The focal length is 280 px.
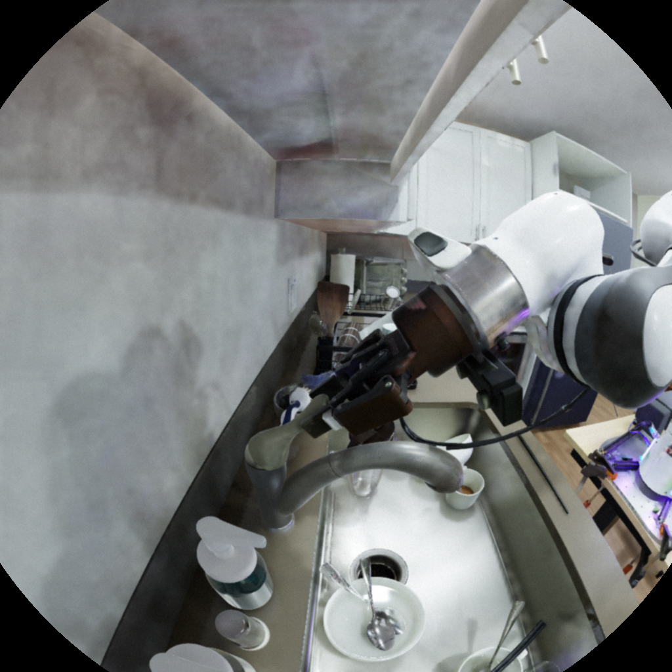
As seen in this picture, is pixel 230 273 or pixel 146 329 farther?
pixel 230 273

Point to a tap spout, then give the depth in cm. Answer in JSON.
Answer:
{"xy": [436, 464], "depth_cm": 25.0}

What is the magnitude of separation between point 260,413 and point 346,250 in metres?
1.729

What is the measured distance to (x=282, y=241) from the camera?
714 millimetres

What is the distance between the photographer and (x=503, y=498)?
1.535 feet

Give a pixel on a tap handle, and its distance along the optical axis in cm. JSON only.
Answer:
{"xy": [260, 450], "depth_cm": 27.4}

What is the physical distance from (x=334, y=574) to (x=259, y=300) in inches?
21.15

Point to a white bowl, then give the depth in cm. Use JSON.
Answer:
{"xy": [399, 625], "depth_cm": 26.4}

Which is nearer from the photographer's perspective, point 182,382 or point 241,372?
point 182,382

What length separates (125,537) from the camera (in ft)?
0.492

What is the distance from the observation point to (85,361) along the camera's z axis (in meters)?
0.142

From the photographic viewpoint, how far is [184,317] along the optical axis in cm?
28.3

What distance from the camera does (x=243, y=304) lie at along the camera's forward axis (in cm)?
46.9

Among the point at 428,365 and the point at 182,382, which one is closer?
the point at 428,365

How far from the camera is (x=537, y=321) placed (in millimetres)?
215

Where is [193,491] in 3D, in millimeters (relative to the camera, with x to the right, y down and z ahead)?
(-177, 194, 280)

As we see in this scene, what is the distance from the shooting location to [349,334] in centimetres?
81.0

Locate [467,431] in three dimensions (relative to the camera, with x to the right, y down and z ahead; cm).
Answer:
(37.5, 27.2, 70.4)

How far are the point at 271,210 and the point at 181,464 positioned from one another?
0.537 m

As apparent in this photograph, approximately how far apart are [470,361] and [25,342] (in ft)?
1.131
